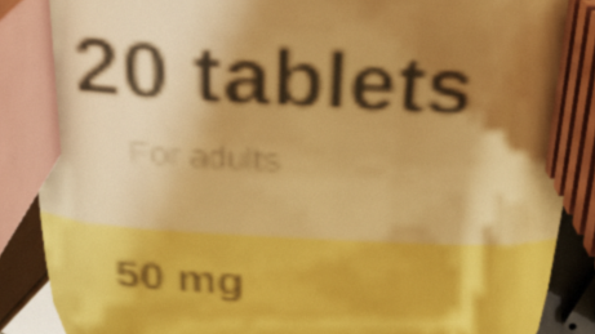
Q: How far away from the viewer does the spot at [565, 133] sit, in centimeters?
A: 9.6 cm.
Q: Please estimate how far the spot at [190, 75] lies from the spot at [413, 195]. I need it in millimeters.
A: 27 mm.
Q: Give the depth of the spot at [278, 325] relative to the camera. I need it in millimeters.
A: 111 mm.
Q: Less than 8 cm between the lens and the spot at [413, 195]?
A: No.
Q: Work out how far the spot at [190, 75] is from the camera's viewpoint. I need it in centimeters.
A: 9.8 cm.
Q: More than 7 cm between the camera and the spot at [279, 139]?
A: Yes.
